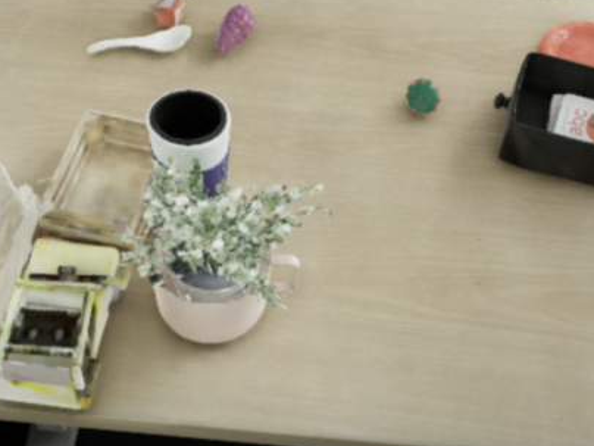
estimated depth of the yellow toy car located at (44, 327):
3.3 feet
farther object (the green potted plant located at (208, 261) | the spot at (383, 96)):
the spot at (383, 96)
straight-line distance the black box located at (528, 102) to the green potted plant located at (208, 261):
1.8 feet
distance from the spot at (585, 13) to the yellow toy car located at (44, 327):
3.0 feet
camera-to-black box located at (528, 102) distance:
4.4 feet
the spot at (337, 80) vs the spot at (199, 236) nearer camera:
the spot at (199, 236)
camera-to-spot at (585, 13) distance:
4.8 feet
depth reading for the spot at (56, 327):
3.3 feet
